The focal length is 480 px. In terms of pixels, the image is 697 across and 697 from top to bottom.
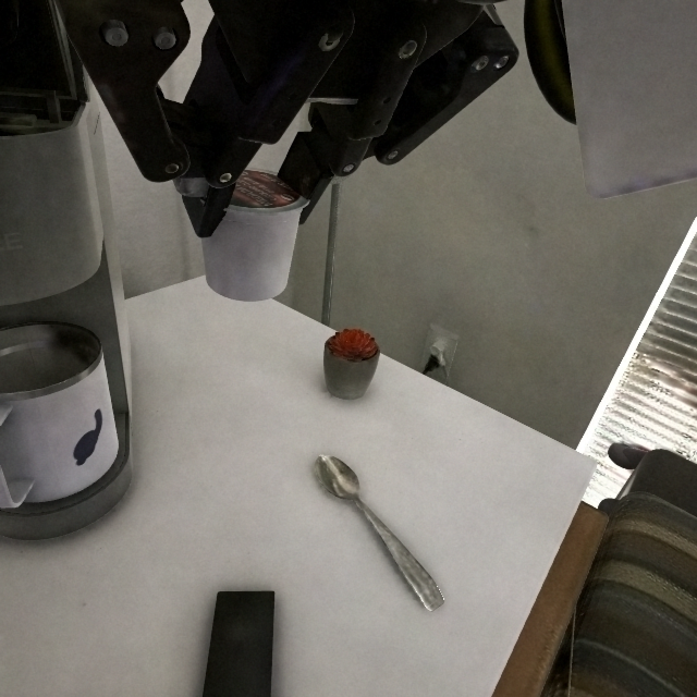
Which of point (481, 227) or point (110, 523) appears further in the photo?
point (481, 227)

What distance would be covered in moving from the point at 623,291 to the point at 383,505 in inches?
23.65

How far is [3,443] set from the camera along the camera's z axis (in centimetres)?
30.9

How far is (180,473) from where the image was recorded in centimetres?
42.2

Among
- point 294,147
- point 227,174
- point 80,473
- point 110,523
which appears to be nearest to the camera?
point 227,174

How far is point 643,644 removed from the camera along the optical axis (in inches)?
15.37

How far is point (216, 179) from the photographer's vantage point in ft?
0.509

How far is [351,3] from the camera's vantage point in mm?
116

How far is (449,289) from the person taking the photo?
0.983 meters

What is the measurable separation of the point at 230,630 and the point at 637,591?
355mm

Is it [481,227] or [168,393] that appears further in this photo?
[481,227]

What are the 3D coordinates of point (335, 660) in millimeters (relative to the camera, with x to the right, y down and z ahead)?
(-8, 199, 309)

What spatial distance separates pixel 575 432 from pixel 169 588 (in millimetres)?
813

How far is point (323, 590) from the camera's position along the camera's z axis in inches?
13.68

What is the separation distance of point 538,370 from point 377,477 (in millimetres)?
593

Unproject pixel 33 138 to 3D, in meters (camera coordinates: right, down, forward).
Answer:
(-0.151, -0.101, 0.233)

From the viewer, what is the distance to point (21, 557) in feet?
1.121
